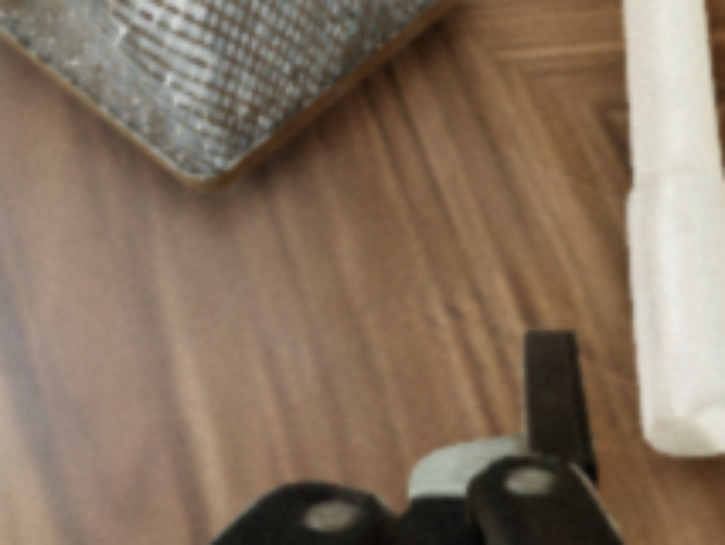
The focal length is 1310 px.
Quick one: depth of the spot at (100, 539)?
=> Around 20.4 cm.
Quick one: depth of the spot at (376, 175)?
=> Around 23.9 cm.
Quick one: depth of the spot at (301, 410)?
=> Around 21.3 cm.
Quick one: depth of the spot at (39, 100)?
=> Around 25.7 cm.
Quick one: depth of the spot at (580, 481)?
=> Around 12.0 cm.
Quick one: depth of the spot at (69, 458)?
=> Around 21.3 cm.
